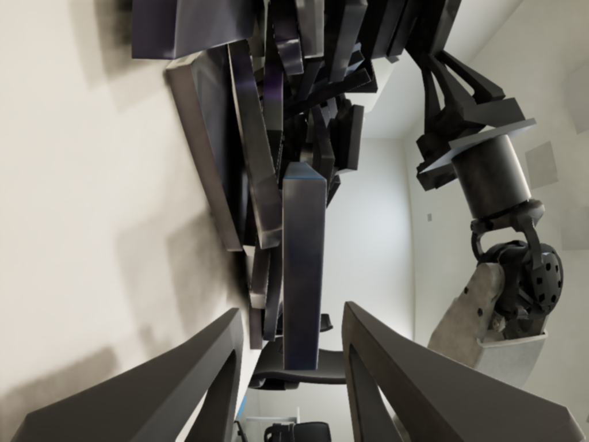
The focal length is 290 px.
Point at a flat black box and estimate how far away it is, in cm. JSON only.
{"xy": [299, 183], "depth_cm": 10.9}
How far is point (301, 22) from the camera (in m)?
0.153
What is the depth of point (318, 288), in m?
0.119
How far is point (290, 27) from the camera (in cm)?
16.8
